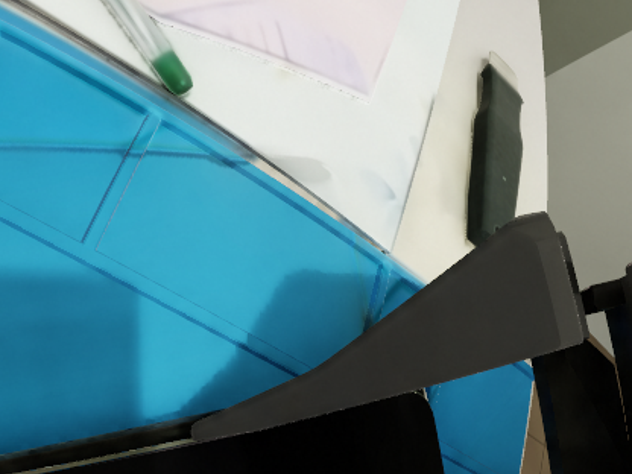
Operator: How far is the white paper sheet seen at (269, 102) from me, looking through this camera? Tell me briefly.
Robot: Estimated at 7.4 inches.
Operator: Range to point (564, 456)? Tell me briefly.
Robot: Maybe 4.7 inches.
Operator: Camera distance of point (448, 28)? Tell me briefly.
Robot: The depth is 11.0 inches.
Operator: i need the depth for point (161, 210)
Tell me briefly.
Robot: Its depth is about 5.9 inches.
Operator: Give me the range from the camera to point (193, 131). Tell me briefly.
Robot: Approximately 6.4 inches.
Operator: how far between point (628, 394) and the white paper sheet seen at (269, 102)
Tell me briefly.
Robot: Straight line: 5.1 inches.
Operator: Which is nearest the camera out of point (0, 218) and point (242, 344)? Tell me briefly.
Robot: point (0, 218)
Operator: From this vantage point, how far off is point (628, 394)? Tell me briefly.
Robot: Maybe 5.1 inches.
